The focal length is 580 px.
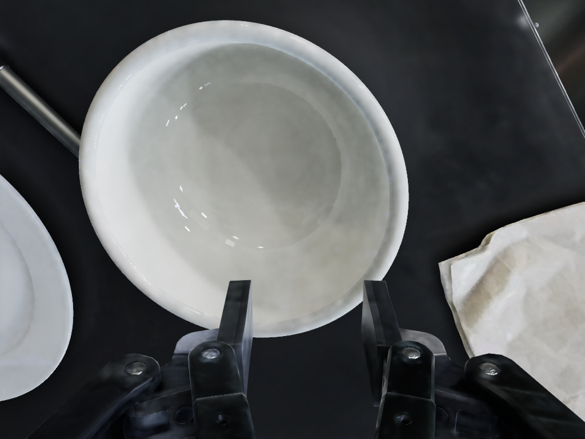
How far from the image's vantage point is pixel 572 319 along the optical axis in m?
0.287

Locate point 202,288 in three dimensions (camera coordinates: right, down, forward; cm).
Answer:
(-4.1, 3.2, 26.4)

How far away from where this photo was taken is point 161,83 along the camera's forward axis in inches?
9.57

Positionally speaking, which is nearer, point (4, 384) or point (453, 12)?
point (453, 12)

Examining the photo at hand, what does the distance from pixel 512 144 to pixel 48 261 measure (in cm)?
24.8

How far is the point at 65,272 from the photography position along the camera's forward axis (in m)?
0.323

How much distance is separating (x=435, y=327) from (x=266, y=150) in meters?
0.130

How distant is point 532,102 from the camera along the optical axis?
25.1 centimetres

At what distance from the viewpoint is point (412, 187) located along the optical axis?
27.7 cm

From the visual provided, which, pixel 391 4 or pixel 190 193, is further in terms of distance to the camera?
pixel 190 193

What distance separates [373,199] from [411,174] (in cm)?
3.5

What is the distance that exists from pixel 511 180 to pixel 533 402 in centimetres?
15.5

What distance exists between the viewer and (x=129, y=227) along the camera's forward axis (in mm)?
255

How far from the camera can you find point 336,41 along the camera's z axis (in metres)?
0.255

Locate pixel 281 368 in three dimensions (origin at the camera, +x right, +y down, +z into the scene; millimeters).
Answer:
(-6, 87, 338)

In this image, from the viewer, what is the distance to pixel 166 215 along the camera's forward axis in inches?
10.81

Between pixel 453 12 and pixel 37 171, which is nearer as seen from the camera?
pixel 453 12
